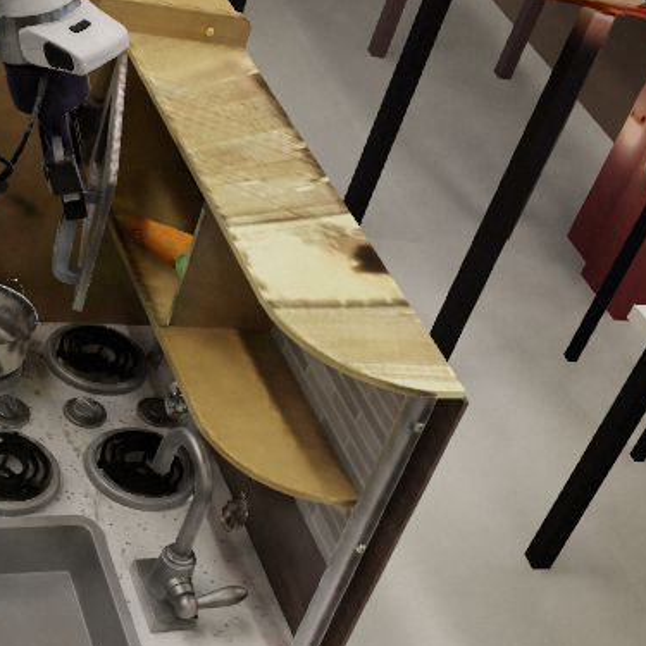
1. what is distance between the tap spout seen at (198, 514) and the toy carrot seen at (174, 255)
30 cm.
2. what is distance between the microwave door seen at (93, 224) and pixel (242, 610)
45 cm.
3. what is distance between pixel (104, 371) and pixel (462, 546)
109 cm.
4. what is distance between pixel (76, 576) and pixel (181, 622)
16 cm.
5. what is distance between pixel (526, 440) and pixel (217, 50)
157 cm.
